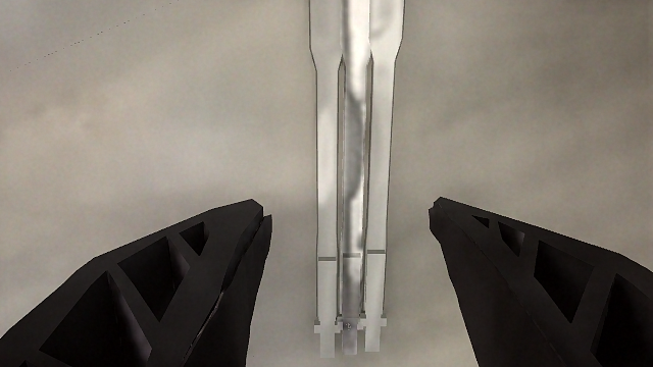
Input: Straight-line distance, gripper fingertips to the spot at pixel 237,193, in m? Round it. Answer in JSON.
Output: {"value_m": 0.03}
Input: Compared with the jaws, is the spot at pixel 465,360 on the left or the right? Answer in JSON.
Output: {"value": "right"}
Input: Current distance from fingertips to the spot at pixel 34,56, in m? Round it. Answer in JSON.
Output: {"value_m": 0.08}
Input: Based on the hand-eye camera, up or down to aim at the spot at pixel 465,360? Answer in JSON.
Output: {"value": "down"}
